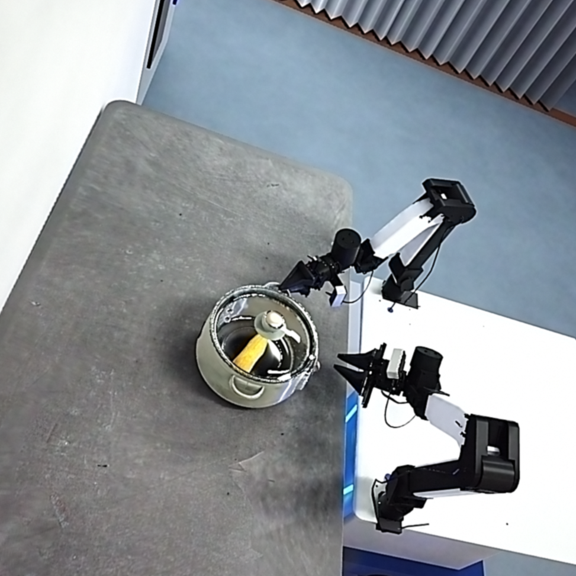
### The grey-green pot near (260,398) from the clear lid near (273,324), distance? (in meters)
0.16 m

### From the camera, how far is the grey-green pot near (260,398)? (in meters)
1.26 m

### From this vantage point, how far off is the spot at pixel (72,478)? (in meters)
1.12 m

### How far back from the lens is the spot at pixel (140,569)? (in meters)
1.08 m

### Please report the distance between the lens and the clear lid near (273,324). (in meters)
1.24 m

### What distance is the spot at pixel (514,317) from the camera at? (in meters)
2.96 m

